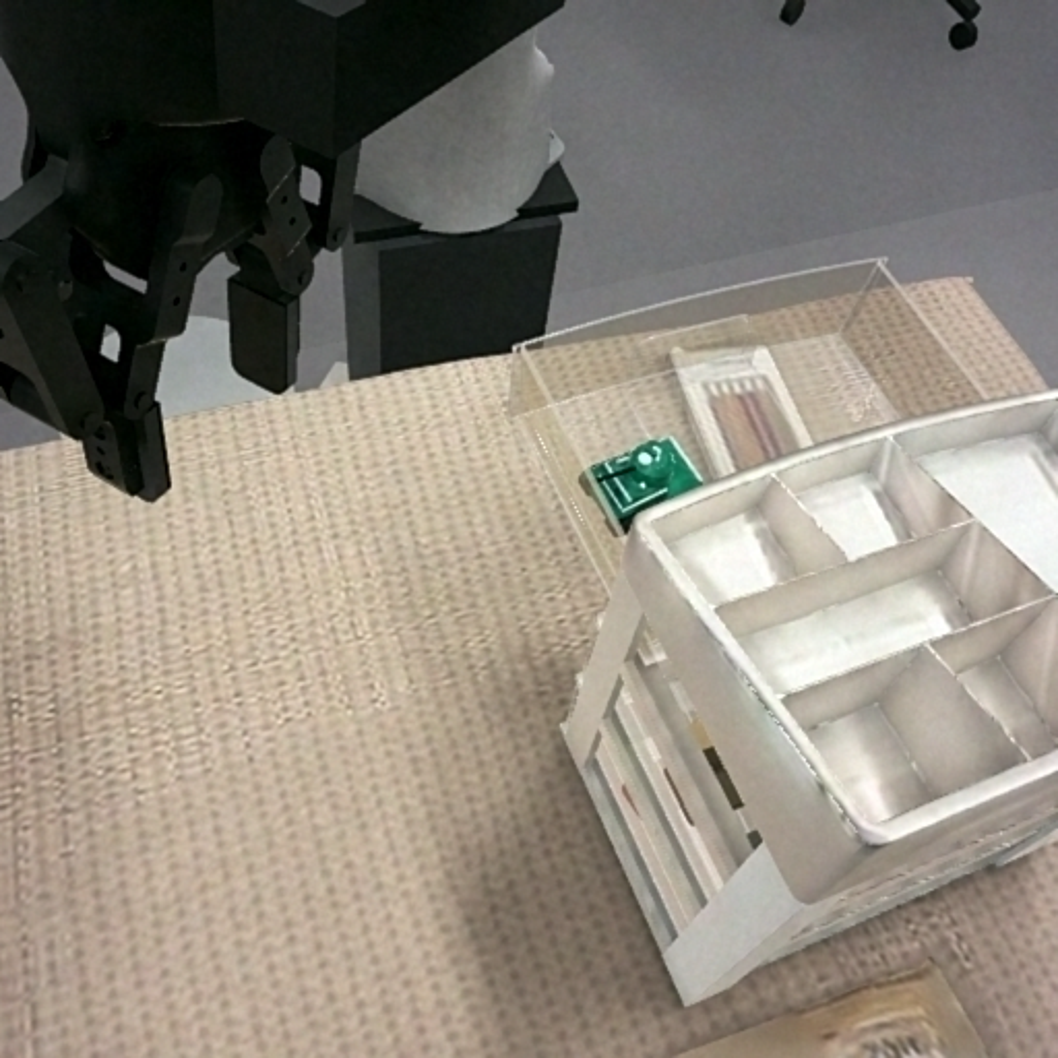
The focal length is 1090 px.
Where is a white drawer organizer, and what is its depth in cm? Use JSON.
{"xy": [928, 722], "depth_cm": 37.5}
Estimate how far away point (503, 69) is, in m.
0.71
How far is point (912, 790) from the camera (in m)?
0.38
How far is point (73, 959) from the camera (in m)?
0.50
